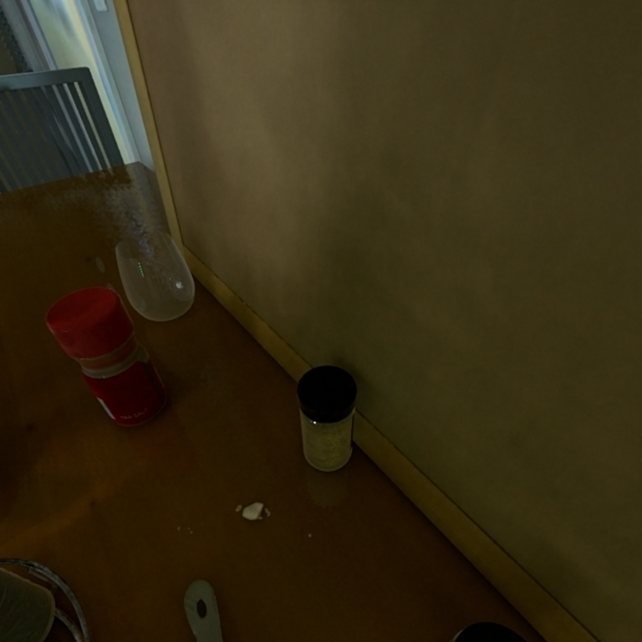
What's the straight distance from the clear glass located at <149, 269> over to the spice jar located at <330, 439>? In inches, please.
10.8 inches or so.
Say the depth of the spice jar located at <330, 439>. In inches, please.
Approximately 11.0 inches.
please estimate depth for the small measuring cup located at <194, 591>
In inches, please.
Roughly 8.9 inches from the viewpoint.
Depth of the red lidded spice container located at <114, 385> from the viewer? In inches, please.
About 12.3 inches.
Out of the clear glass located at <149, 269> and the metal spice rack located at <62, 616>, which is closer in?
The metal spice rack, by the look of it.
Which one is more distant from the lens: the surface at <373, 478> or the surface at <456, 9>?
the surface at <373, 478>
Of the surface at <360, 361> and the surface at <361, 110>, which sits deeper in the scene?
The surface at <360, 361> is the more distant one.
